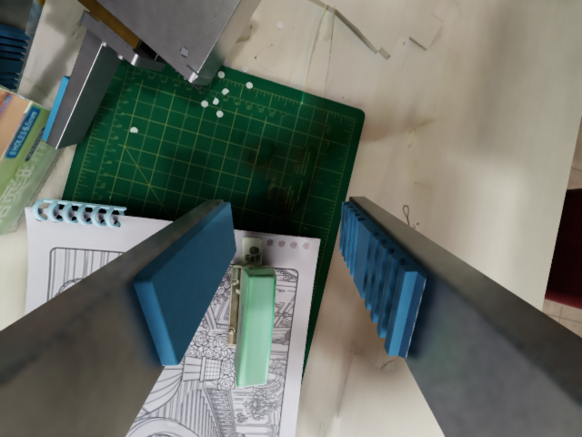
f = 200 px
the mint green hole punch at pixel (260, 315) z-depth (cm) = 12.2
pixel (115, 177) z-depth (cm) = 15.9
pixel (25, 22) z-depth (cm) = 11.8
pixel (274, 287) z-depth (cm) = 12.4
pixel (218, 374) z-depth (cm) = 16.4
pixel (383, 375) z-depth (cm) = 18.6
